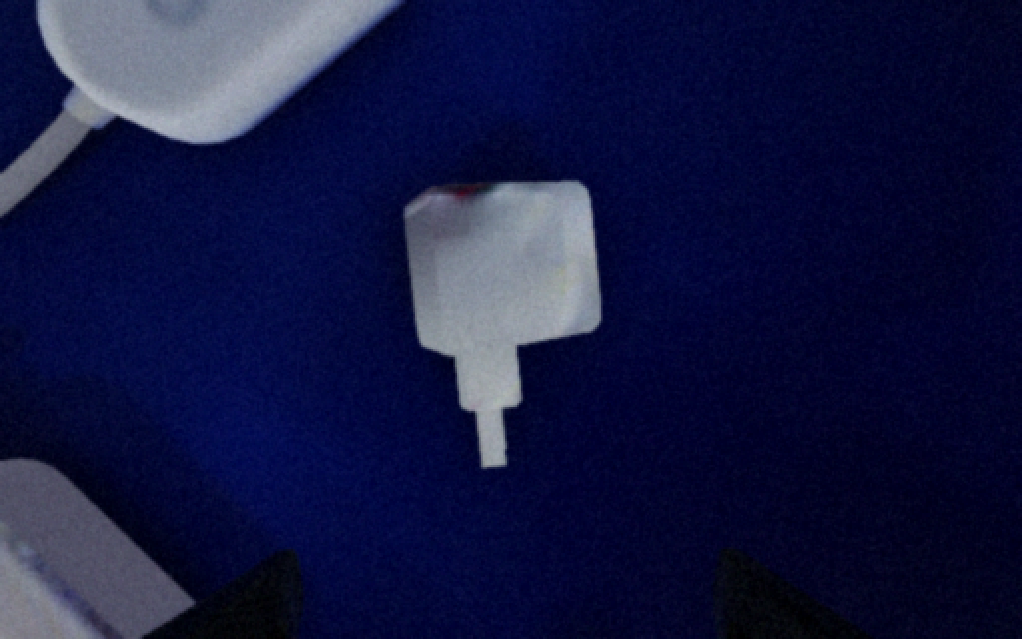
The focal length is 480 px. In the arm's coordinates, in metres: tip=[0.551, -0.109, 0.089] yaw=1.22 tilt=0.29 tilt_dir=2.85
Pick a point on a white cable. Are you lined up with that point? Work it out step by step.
White cable: pixel (68, 134)
Spot straight below the gripper: (508, 477)
Offset right in the picture ≈ -0.127 m
Offset up in the picture ≈ 0.103 m
Picture right, in the arm's axes = (cos(yaw), sin(yaw)) = (cos(1.22), sin(1.22)) = (0.344, 0.939)
Picture up, in the arm's axes = (-sin(yaw), cos(yaw)) = (-0.939, 0.344)
Move = offset right · picture right + offset up · picture up = -0.127 · (0.344, 0.939) + 0.103 · (-0.939, 0.344) = (-0.140, -0.084) m
Goal = tip + move = (0.551, -0.109) + (-0.140, -0.084) = (0.411, -0.193) m
Length of the move = √((-0.140)² + (-0.084)²) = 0.163 m
Lined up (within 0.02 m)? 0.163 ≥ 0.02, so no
